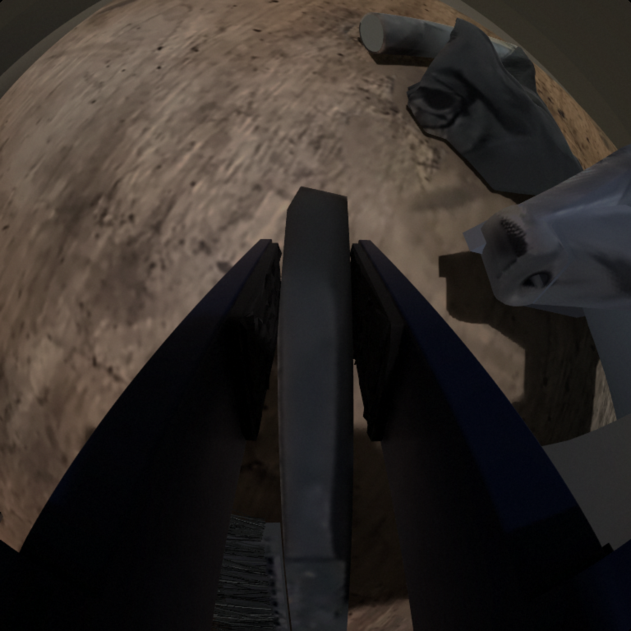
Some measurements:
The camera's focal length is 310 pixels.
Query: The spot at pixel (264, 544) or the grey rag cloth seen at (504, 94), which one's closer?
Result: the spot at pixel (264, 544)
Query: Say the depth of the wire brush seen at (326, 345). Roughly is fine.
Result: ~8 centimeters
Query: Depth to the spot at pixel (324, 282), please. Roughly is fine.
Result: ~8 centimeters
